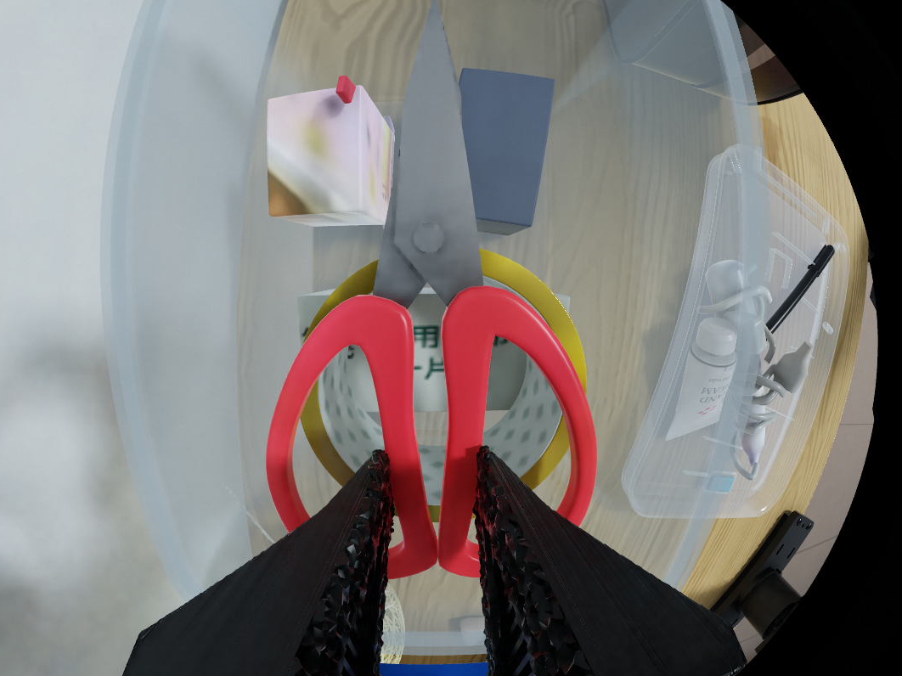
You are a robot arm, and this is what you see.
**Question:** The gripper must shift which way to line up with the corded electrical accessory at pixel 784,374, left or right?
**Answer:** right

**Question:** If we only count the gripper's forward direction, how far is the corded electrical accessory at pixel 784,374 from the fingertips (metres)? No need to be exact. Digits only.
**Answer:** 0.07

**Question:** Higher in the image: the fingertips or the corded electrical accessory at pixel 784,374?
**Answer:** the corded electrical accessory at pixel 784,374

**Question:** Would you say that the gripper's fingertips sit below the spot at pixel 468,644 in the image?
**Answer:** no

